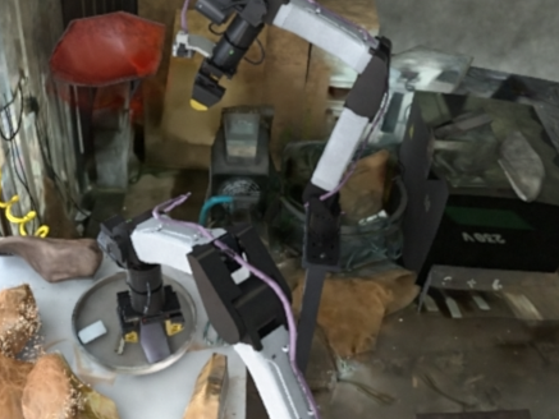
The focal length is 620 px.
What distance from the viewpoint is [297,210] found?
2.168 metres

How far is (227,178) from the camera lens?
1.908 meters

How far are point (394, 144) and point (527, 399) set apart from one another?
1.196 meters

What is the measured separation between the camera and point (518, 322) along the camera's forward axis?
2087mm

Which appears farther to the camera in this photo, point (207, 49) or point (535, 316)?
point (535, 316)

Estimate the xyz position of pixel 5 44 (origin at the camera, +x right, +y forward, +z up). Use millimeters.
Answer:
(-769, 1588, 466)

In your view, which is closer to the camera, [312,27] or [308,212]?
[312,27]

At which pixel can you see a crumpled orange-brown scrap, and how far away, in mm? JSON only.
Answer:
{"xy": [353, 334], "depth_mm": 1985}

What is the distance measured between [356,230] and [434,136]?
439 mm

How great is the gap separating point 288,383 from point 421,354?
1303mm

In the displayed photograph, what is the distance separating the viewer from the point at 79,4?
6.905ft

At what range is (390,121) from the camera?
262.0cm

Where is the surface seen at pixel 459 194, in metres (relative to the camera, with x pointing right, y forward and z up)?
(0.550, 1.840, 0.046)

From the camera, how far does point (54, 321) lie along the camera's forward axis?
44.78 inches

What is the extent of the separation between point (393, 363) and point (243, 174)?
30.30 inches

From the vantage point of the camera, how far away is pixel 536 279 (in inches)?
79.29

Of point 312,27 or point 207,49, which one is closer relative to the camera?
point 312,27

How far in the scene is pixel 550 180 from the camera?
193.4 centimetres
